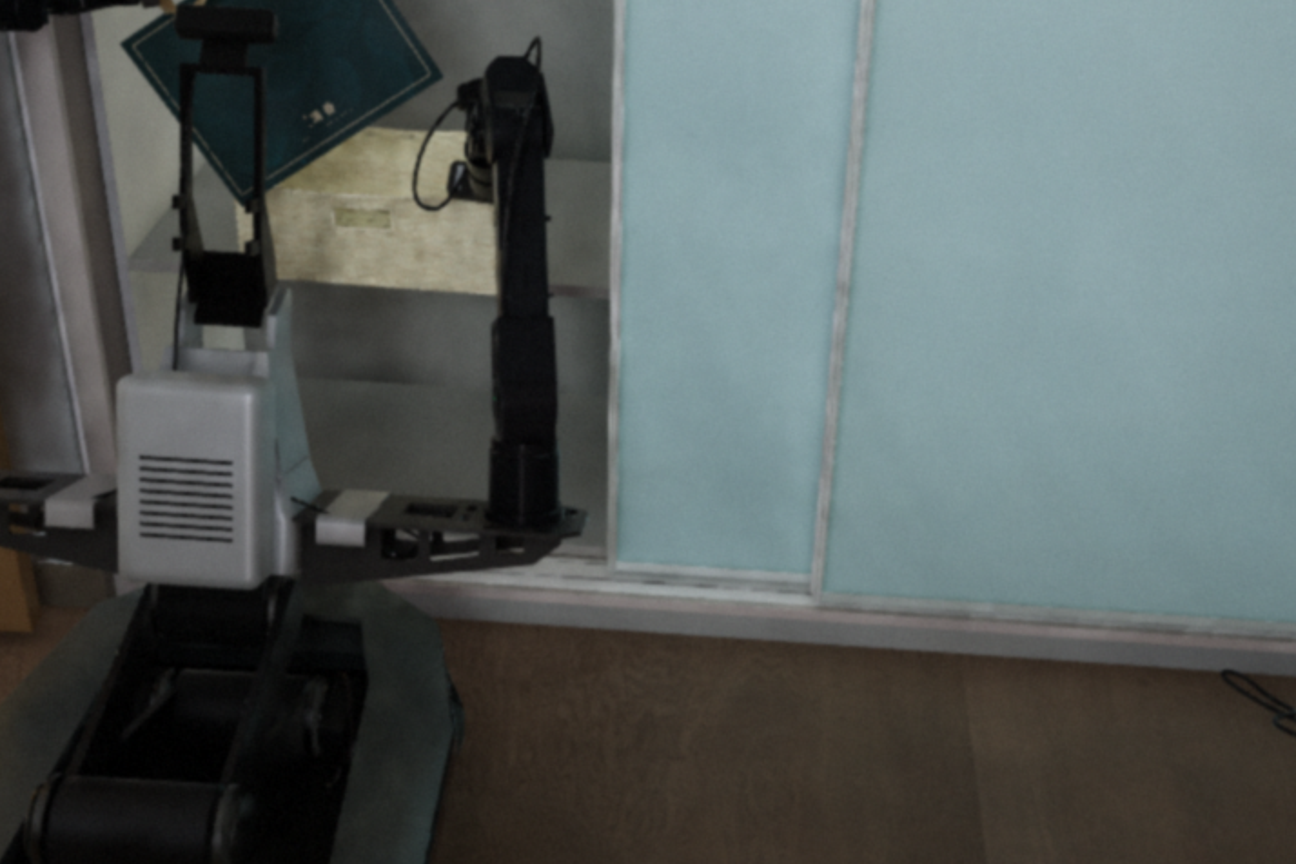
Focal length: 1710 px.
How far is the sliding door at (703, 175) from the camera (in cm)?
224.3
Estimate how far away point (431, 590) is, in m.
2.569
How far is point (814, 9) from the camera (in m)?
2.125
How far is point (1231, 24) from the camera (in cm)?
206.3
